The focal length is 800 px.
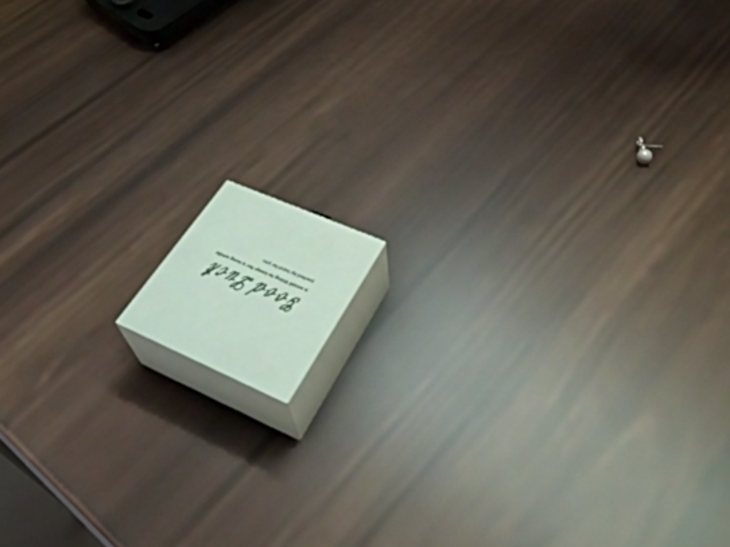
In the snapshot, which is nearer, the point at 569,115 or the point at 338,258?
the point at 338,258

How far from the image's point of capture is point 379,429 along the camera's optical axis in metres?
0.32

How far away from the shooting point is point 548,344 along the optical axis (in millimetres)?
333

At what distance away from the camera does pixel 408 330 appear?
341 mm

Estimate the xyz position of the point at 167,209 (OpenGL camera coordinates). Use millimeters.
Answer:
(-94, 31, -386)

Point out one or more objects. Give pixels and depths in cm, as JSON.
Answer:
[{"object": "white box", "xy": [226, 282], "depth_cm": 31.9}]

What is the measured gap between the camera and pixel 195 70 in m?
0.44

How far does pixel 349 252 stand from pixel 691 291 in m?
0.15

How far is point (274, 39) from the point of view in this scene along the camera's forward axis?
17.63 inches

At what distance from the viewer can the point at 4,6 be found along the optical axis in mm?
479

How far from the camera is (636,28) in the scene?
434 mm

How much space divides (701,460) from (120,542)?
21.8 centimetres

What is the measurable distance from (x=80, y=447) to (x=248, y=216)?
0.368 ft

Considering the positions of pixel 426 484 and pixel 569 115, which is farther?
pixel 569 115

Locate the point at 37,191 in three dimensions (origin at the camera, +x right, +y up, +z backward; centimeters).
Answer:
(-16.0, 4.0, -39.7)

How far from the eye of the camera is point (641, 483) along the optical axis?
0.30m

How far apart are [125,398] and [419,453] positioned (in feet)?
0.40

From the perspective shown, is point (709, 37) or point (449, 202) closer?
point (449, 202)
